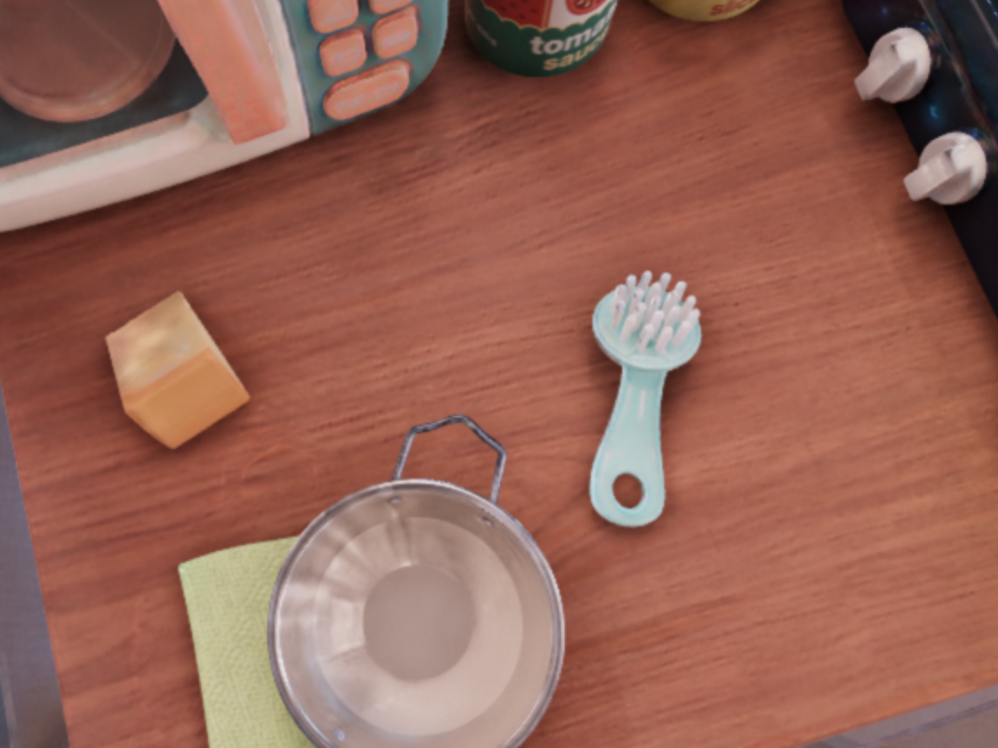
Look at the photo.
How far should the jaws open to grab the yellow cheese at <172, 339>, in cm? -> 4.1 centimetres
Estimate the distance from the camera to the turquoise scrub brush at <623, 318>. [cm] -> Looks like 27.9 centimetres.
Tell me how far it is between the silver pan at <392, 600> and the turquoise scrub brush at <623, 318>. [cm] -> Roughly 14.0 centimetres in a straight line.
